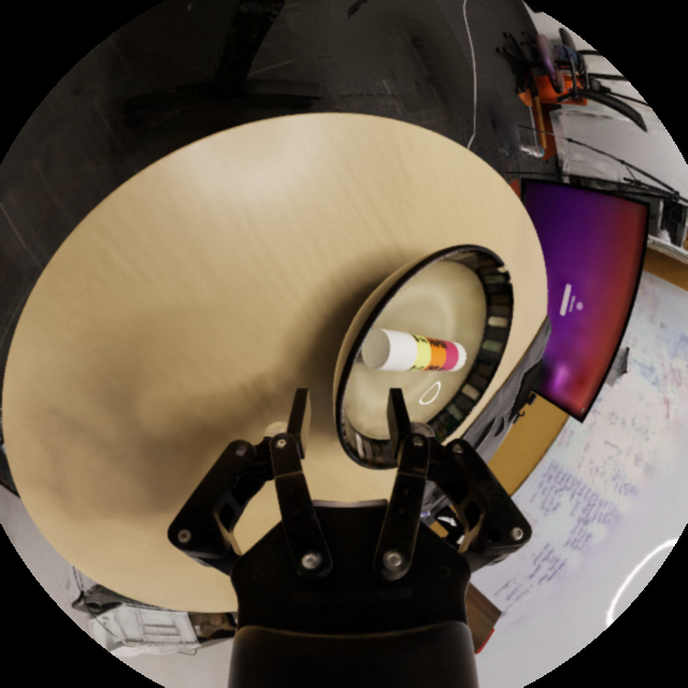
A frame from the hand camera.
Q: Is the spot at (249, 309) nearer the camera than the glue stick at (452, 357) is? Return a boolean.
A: True
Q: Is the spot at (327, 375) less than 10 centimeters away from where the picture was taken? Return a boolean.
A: False
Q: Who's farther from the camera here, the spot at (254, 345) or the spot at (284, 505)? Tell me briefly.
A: The farther one is the spot at (254, 345).
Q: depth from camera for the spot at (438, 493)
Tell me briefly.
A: It's roughly 50 centimeters from the lens.
